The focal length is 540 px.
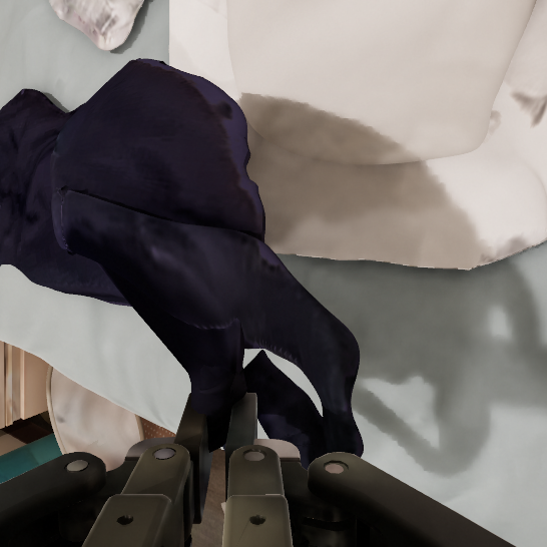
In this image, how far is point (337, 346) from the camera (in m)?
0.159

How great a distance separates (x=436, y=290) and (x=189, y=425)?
223 mm

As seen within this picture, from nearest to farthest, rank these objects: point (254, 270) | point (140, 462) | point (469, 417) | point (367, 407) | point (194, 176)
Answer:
1. point (140, 462)
2. point (254, 270)
3. point (194, 176)
4. point (469, 417)
5. point (367, 407)

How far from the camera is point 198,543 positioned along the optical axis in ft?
5.407

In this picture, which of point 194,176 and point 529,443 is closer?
point 194,176

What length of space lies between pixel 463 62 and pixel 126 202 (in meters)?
0.181

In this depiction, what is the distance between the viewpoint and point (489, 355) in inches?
12.78

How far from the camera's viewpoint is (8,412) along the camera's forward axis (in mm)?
1457

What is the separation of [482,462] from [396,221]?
0.159 metres

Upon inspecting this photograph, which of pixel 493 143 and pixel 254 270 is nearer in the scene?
pixel 254 270

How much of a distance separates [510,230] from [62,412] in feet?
3.977

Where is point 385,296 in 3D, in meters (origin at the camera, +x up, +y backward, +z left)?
(-0.015, -0.346, -0.072)

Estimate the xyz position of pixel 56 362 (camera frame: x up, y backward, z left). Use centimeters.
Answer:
(-9.7, -58.0, 23.7)

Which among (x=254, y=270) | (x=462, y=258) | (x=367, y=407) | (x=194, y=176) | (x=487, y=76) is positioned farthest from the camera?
(x=367, y=407)

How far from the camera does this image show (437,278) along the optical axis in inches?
12.91

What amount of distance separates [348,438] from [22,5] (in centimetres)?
51.2

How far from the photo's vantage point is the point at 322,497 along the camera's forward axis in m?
0.115

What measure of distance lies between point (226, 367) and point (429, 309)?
0.684ft

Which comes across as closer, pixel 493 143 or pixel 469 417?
pixel 493 143

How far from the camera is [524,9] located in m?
0.247

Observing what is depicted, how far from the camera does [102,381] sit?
54.0cm

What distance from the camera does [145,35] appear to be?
43.6cm

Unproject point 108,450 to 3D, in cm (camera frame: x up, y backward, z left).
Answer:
(-44.5, -134.2, 41.5)
